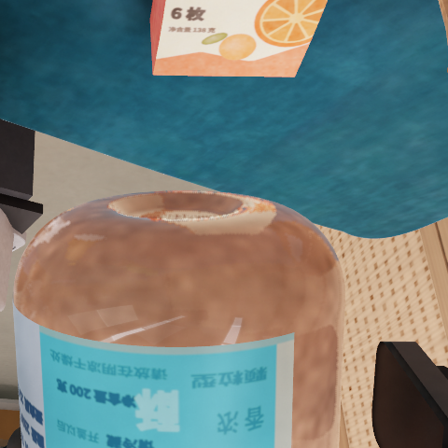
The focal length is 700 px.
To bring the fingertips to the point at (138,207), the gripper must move 0.3 inches to the left, 1.4 inches up and 0.3 inches forward.
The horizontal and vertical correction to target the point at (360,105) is 5.4 inches to the right and 1.3 inches up.
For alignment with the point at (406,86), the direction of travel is right.
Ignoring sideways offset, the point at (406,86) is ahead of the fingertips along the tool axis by 15.0 inches.
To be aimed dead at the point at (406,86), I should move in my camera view up.
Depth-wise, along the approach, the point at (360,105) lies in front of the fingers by 15.6 inches.
